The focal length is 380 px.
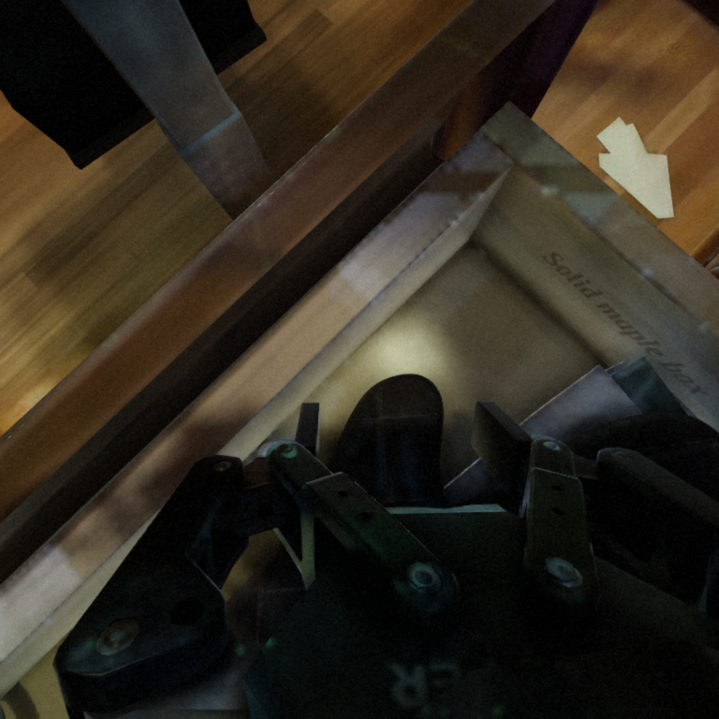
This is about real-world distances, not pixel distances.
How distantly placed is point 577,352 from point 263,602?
198 mm

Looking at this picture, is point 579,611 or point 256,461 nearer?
point 579,611

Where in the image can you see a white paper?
[642,170]

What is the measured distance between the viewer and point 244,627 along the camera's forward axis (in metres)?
0.172

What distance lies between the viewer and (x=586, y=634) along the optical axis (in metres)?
0.063

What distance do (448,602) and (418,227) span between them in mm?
118

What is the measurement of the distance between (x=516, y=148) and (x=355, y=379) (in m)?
0.124

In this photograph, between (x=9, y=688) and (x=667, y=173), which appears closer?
(x=9, y=688)

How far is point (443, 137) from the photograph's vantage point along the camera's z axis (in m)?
0.170

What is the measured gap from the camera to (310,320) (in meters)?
0.137

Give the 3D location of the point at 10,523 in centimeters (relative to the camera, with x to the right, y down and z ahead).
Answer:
(-13.0, 6.1, 14.0)

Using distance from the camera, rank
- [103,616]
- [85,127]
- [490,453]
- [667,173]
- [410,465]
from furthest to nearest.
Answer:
[667,173] → [85,127] → [410,465] → [490,453] → [103,616]

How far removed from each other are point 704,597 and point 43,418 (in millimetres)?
159

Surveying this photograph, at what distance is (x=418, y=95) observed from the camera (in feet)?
0.342

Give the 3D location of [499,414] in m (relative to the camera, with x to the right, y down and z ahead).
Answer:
(0.054, 0.021, 0.147)

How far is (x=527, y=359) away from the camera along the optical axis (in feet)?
0.652

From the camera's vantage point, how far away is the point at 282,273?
15.2 centimetres

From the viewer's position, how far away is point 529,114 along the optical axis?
0.618 ft
